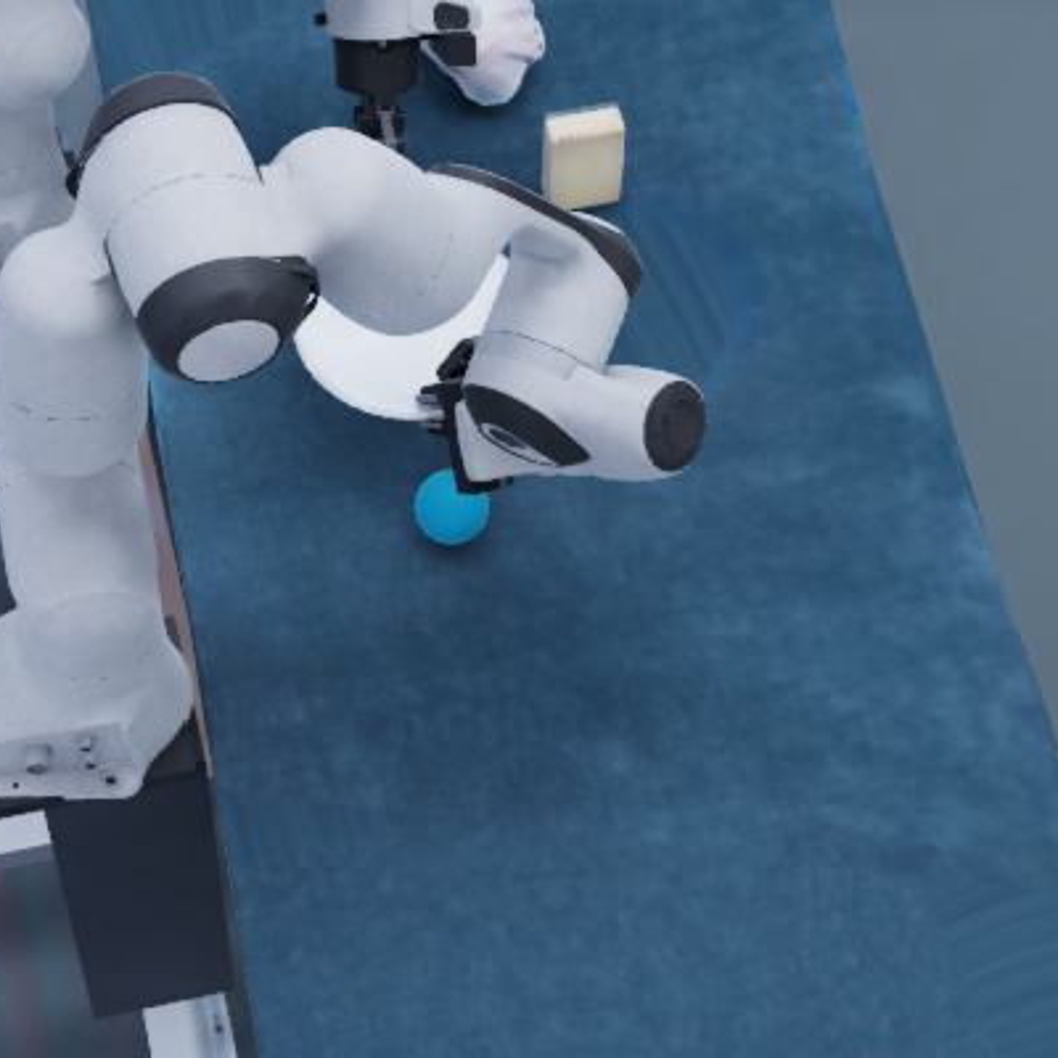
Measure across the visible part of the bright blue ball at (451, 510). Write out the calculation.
Real size: about 6.2 cm
Endpoints: (418, 490), (480, 529)
Size in pixels = sqrt((480 - 418)^2 + (529 - 490)^2) = 73 px
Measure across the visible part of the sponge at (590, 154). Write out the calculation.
Real size: about 7.4 cm
Endpoints: (542, 154), (623, 154)
Size in pixels = 623 - 542 = 81 px
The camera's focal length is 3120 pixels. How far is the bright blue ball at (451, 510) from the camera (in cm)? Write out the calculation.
Depth = focal length * real size / size in pixels = 3120 * 6.2 / 73 = 265.0 cm
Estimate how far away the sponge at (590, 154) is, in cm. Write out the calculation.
Depth = focal length * real size / size in pixels = 3120 * 7.4 / 81 = 285.0 cm
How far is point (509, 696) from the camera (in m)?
2.606
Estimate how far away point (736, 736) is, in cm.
258.5
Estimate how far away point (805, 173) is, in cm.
286.4
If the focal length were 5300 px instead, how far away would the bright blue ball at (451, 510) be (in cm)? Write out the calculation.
Depth = focal length * real size / size in pixels = 5300 * 6.2 / 73 = 450.1 cm
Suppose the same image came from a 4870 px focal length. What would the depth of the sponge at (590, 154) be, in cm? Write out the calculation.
Depth = focal length * real size / size in pixels = 4870 * 7.4 / 81 = 444.9 cm
